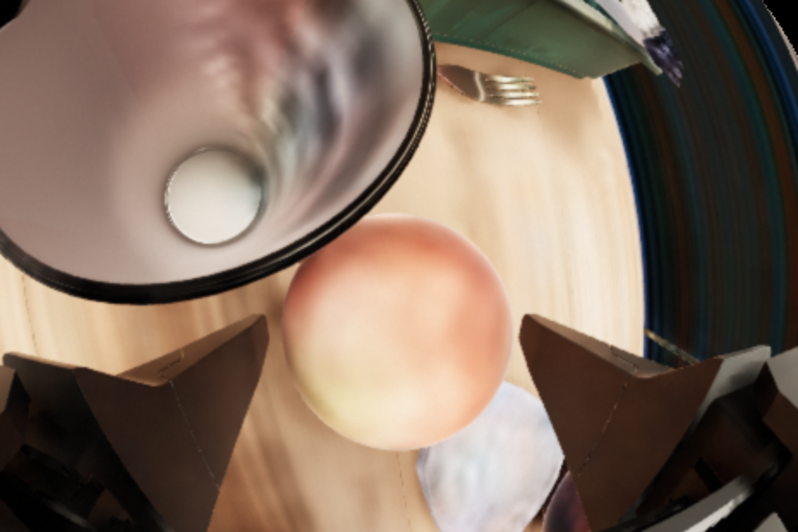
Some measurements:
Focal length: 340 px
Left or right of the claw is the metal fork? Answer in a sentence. To line up with the metal fork, the gripper must shift right.
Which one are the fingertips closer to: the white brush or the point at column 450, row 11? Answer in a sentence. For the white brush versus the point at column 450, row 11, the item nearer the tool tip is the point at column 450, row 11.
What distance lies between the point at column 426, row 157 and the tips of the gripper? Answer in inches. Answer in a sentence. Right now, the point at column 426, row 157 is 3.8 inches from the gripper tips.
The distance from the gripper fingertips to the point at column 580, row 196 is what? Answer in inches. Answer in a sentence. Distance from the claw tips to the point at column 580, row 196 is estimated at 7.9 inches.
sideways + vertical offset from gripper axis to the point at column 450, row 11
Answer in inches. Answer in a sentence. The in-plane displacement from the gripper axis to the point at column 450, row 11 amounts to 1.2 inches to the right and 5.3 inches up.
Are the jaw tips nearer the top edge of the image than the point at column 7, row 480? Yes.
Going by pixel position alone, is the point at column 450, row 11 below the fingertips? No.
